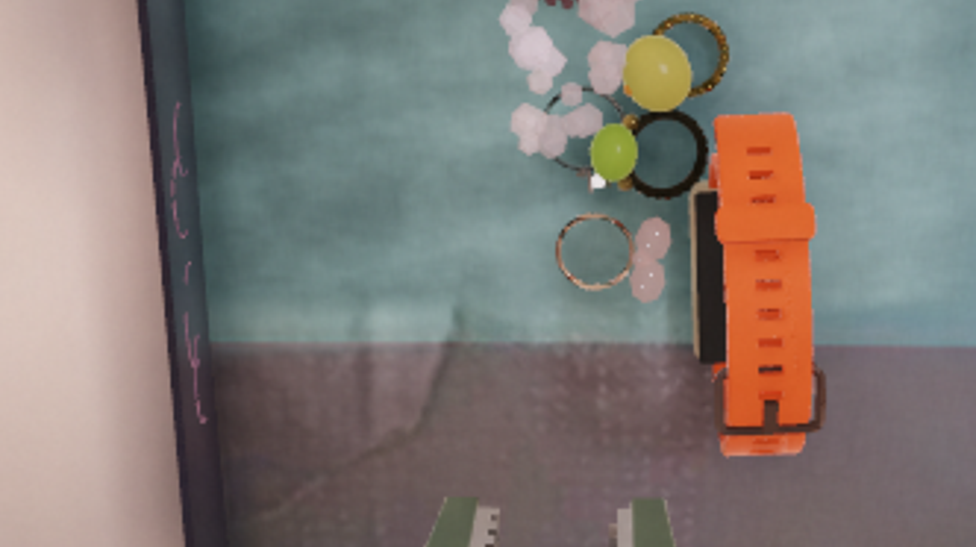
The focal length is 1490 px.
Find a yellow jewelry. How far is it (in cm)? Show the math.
Pixel: (665, 66)
Opposite edges: (631, 96), (720, 29)
Size in pixels = sqrt((720 - 631)^2 + (96 - 29)^2) = 111 px
Actual size: about 2.5 cm
Depth = focal length * actual size / size in pixels = 1490 * 2.5 / 111 = 33.6 cm
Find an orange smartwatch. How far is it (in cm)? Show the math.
Pixel: (751, 380)
Opposite edges: (742, 114), (766, 455)
Size in pixels = sqrt((766 - 742)^2 + (455 - 114)^2) = 342 px
Actual size: about 7.1 cm
Depth = focal length * actual size / size in pixels = 1490 * 7.1 / 342 = 30.9 cm
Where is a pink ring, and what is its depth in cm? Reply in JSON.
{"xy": [642, 289], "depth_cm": 34.5}
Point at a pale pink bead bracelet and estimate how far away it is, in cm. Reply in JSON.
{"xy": [598, 10], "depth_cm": 31.6}
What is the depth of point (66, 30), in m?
0.328
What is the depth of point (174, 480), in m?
0.366
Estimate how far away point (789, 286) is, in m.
0.289
